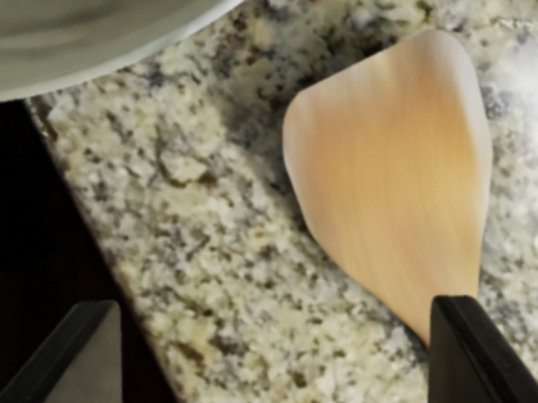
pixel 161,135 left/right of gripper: left
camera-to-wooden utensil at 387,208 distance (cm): 28.9
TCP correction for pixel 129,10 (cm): left: 4.9 / up: 5.8
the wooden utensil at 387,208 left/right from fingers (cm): right: 4.3
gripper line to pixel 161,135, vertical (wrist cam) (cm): up: 0.8
